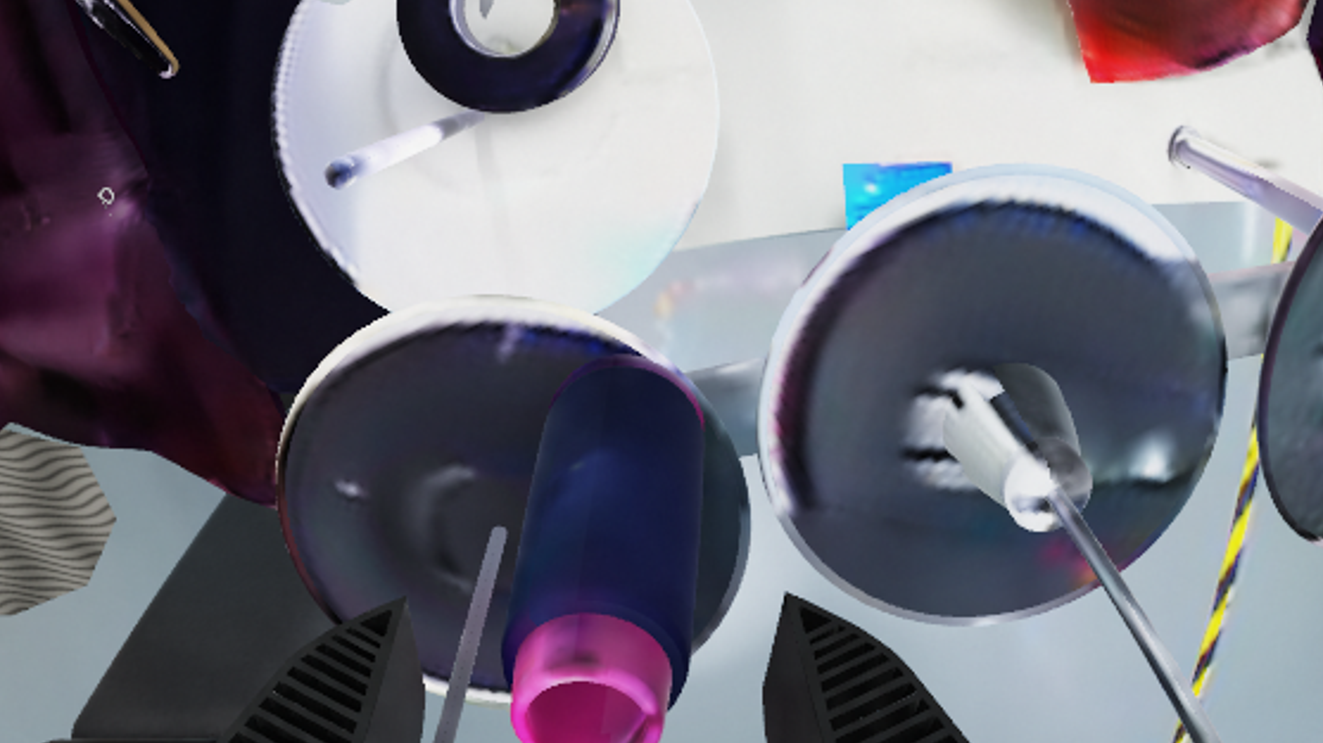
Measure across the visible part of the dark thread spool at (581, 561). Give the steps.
Physical size ≈ 3.1 cm
Edges: (518, 556), (697, 571)
Size in pixels = sqrt((697 - 518)^2 + (571 - 556)^2) = 180 px
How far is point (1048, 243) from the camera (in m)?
0.181
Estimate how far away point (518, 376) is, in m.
0.209
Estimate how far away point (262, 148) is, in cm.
40.5
